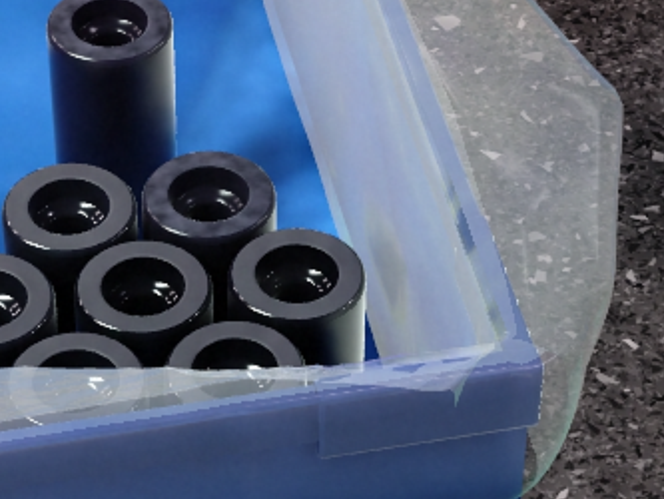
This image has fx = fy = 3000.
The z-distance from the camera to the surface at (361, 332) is 113.7 centimeters.
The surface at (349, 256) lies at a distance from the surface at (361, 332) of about 2.9 centimeters.
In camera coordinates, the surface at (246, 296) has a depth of 111.6 centimeters.
